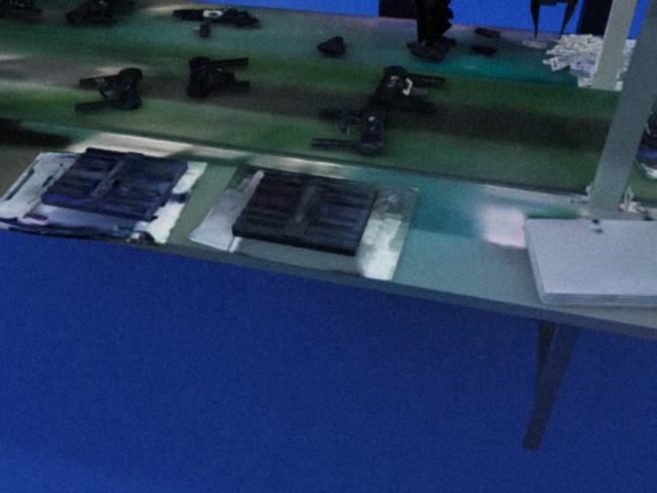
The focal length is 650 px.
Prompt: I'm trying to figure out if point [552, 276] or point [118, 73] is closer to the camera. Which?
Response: point [552, 276]

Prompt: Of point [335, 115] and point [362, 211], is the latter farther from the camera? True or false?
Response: false

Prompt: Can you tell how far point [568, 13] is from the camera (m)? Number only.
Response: 1.55

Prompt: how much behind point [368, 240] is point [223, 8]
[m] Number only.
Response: 0.71

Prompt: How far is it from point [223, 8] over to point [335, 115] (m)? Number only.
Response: 0.65

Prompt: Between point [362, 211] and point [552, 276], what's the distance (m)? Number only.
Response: 0.34

